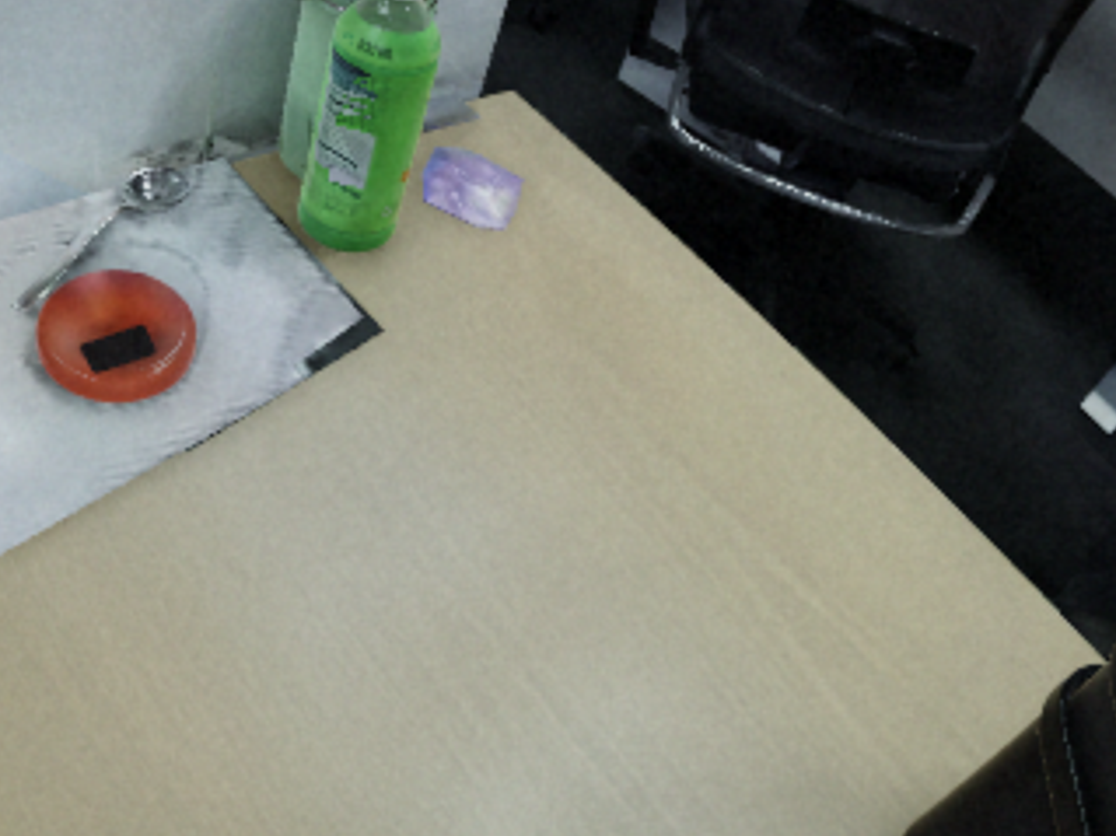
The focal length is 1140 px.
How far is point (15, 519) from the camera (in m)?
0.545
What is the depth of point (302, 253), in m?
0.730
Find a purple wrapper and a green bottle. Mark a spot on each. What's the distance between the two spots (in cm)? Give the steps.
Purple wrapper: pixel (470, 183), depth ≈ 81.5 cm
Green bottle: pixel (372, 127), depth ≈ 66.8 cm
Offset in the image plane ≈ 6.6 cm
Depth offset = 81.5 - 66.8 = 14.7 cm
Total distance = √(offset in the image plane² + depth offset²) = √(6.6² + 14.7²) = 16.1 cm
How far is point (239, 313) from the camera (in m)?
0.681
